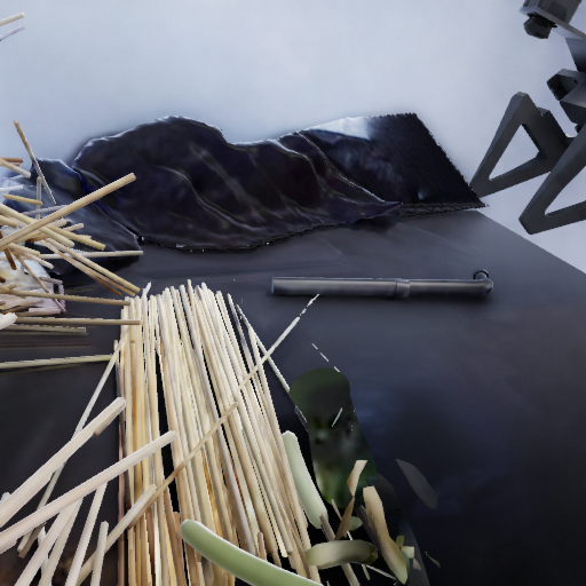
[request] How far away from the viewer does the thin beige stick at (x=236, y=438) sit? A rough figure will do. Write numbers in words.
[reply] thirty centimetres
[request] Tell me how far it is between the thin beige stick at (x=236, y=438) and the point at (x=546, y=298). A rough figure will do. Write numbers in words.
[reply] thirty-one centimetres
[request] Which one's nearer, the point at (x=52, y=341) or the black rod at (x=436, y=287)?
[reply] the point at (x=52, y=341)
